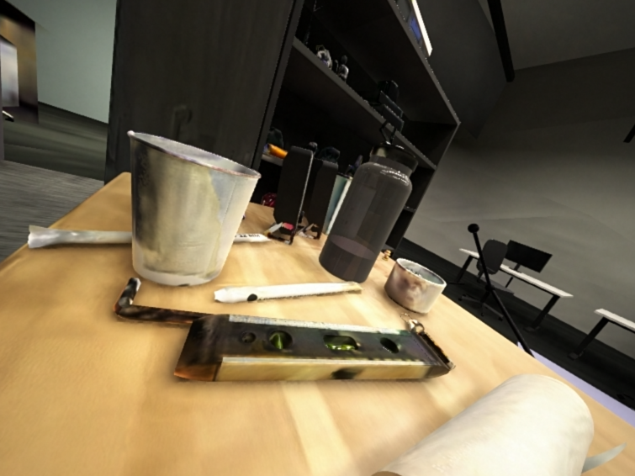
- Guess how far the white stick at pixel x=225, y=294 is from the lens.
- 20.3 centimetres.
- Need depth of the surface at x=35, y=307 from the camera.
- 14.0 centimetres.
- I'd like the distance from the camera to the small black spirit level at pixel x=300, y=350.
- 16.0 centimetres.
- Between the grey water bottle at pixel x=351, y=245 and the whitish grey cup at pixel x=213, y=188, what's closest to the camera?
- The whitish grey cup.
